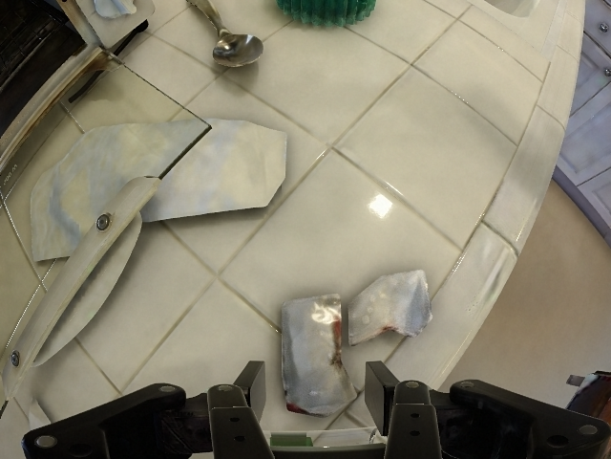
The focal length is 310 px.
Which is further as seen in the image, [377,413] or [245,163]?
[245,163]

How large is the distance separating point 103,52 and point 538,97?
40.4 cm

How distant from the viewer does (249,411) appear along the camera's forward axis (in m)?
0.067

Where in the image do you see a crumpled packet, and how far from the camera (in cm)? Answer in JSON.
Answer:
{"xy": [313, 325], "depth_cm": 16.2}

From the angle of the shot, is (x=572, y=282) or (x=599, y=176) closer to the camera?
(x=599, y=176)

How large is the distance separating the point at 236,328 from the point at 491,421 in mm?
142

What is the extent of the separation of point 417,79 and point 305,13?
0.112 m

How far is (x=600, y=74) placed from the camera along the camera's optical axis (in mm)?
613

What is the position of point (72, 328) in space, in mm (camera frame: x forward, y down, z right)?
(147, 62, -148)

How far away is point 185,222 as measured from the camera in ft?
0.618

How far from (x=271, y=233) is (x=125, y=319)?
11.4 centimetres

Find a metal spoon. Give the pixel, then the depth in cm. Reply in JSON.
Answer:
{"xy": [248, 53], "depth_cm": 21.6}

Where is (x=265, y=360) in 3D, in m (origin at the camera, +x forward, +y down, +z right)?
(0.168, 0.077, -0.023)

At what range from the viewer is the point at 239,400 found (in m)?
0.081

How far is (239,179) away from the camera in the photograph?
0.180m

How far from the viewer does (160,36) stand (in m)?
0.233

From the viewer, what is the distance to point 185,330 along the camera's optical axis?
172 mm

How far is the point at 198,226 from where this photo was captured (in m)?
0.188

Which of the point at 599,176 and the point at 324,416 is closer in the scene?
the point at 324,416
